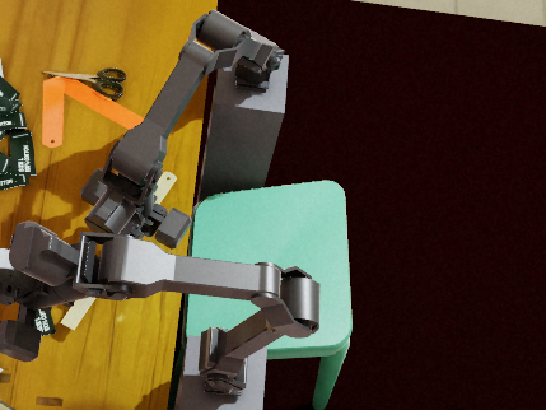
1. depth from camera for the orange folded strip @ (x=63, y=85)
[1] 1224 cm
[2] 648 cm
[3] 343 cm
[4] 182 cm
4
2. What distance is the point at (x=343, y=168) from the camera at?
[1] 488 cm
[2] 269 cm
2
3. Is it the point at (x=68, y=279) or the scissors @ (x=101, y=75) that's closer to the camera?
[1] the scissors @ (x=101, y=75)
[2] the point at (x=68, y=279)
2
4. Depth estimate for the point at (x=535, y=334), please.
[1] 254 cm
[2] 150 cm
1
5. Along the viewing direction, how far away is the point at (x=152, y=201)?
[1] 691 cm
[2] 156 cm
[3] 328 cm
2
